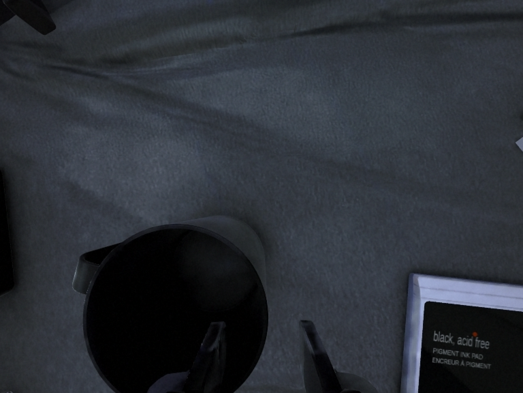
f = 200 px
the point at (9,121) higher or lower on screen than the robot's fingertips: higher
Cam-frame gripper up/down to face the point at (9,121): up
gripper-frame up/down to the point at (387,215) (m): 0.055 up
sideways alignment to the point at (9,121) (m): 0.250 left
